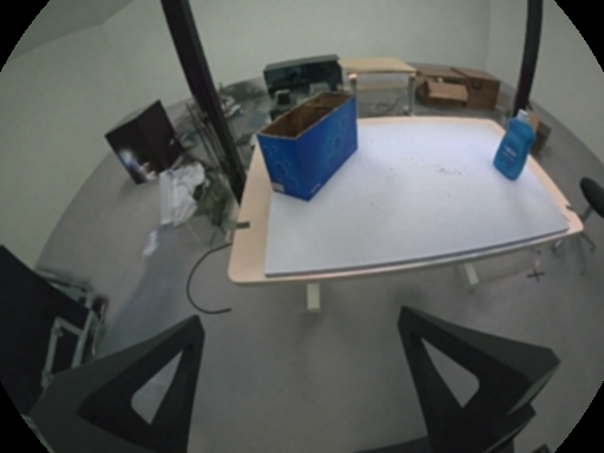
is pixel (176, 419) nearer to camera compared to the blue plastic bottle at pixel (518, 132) yes
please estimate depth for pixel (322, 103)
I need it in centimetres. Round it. 56 cm
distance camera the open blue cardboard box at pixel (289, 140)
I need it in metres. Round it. 0.40 m
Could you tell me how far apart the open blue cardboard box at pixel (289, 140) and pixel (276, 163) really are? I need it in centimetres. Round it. 8 cm
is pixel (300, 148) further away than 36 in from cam no
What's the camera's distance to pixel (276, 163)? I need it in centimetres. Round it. 47 cm
